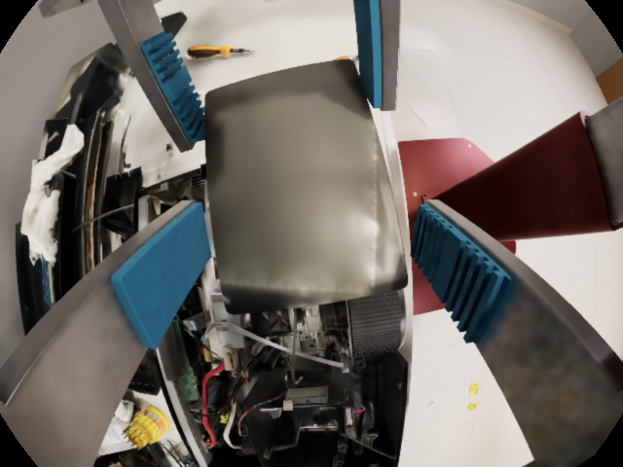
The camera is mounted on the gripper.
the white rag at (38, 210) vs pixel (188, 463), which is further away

Pixel (188, 463)

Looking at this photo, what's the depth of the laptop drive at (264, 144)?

Around 0.09 metres

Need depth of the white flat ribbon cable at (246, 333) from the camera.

Around 0.16 metres

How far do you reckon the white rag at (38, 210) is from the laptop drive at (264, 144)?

Around 0.32 metres

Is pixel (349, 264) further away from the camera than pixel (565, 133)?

No

